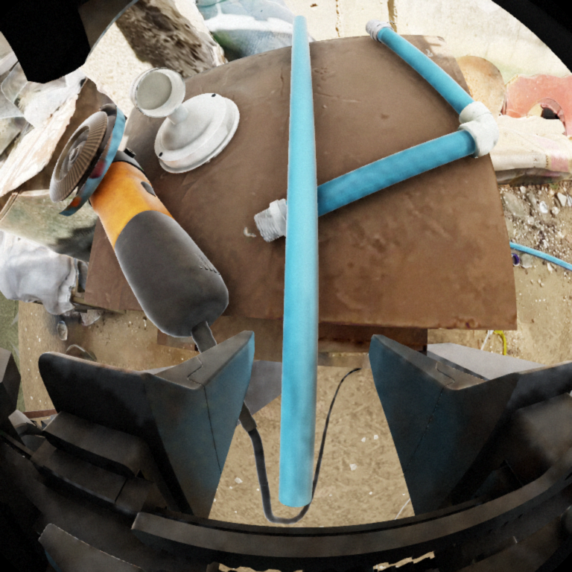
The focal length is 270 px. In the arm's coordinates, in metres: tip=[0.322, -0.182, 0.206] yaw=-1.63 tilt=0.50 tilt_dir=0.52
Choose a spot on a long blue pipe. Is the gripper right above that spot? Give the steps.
Long blue pipe: at (295, 400)
Where the gripper would land: (347, 331)
Offset right in the image ≈ -0.014 m
Offset up in the image ≈ -0.034 m
Image right, in the arm's axes = (cos(yaw), sin(yaw)) = (cos(-1.63), sin(-1.63)) = (-0.059, -0.998)
Image up, in the arm's axes = (-sin(yaw), cos(yaw)) = (0.998, -0.059)
Move = offset right * image right + offset up * image up = -0.014 * (-0.059, -0.998) + (-0.034) * (0.998, -0.059) = (-0.033, 0.016) m
New position = tip + move = (0.322, -0.182) + (-0.033, 0.016) = (0.289, -0.166) m
Length of the move = sqrt((-0.033)^2 + 0.016^2) = 0.037 m
Lined up (within 0.02 m)? 0.037 >= 0.02, so no
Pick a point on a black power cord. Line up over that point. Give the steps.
Black power cord: at (258, 442)
Where the gripper would land: (347, 331)
Offset right in the image ≈ -0.047 m
Offset up in the image ≈ -0.081 m
Image right, in the arm's axes = (cos(yaw), sin(yaw)) = (cos(-1.63), sin(-1.63)) = (-0.059, -0.998)
Image up, in the arm's axes = (-sin(yaw), cos(yaw)) = (0.998, -0.059)
Move = offset right * image right + offset up * image up = -0.047 * (-0.059, -0.998) + (-0.081) * (0.998, -0.059) = (-0.078, 0.052) m
New position = tip + move = (0.322, -0.182) + (-0.078, 0.052) = (0.244, -0.130) m
Length of the move = sqrt((-0.078)^2 + 0.052^2) = 0.094 m
Lined up before moving (within 0.02 m)? 0.094 >= 0.02, so no
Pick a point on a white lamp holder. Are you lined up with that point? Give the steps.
White lamp holder: at (186, 125)
Where the gripper would land: (347, 331)
Offset right in the image ≈ -0.145 m
Offset up in the image ≈ 0.199 m
Image right, in the arm's axes = (cos(yaw), sin(yaw)) = (cos(-1.63), sin(-1.63)) = (-0.059, -0.998)
Image up, in the arm's axes = (-sin(yaw), cos(yaw)) = (0.998, -0.059)
Move = offset right * image right + offset up * image up = -0.145 * (-0.059, -0.998) + 0.199 * (0.998, -0.059) = (0.207, 0.133) m
New position = tip + move = (0.322, -0.182) + (0.207, 0.133) = (0.529, -0.049) m
Length of the move = sqrt(0.207^2 + 0.133^2) = 0.246 m
Lined up (within 0.02 m)? 0.246 >= 0.02, so no
